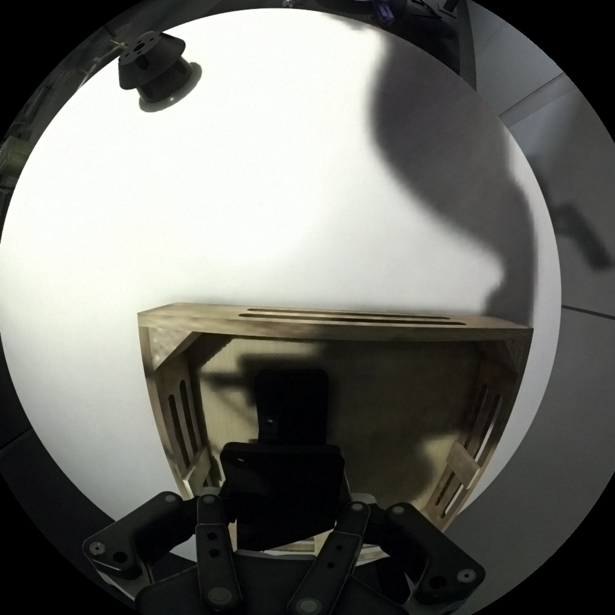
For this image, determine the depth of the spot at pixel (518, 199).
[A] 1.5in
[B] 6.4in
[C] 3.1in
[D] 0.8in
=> B
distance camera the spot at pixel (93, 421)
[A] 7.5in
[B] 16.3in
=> A
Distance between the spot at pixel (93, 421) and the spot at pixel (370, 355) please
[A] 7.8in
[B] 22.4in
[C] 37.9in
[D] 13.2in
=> D
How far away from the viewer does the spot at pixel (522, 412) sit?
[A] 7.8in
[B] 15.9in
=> A
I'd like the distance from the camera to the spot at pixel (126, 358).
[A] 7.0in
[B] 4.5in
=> A
